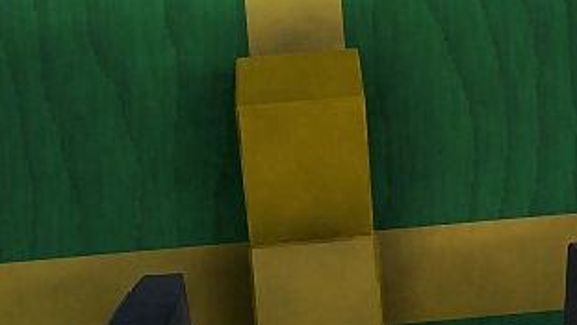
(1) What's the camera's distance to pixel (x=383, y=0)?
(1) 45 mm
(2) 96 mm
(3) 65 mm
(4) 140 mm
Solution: (4) 140 mm
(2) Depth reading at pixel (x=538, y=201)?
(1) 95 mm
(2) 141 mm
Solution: (2) 141 mm
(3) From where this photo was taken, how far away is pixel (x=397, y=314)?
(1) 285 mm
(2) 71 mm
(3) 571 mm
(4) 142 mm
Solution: (4) 142 mm
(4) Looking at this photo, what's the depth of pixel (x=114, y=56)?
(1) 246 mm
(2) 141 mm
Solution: (2) 141 mm
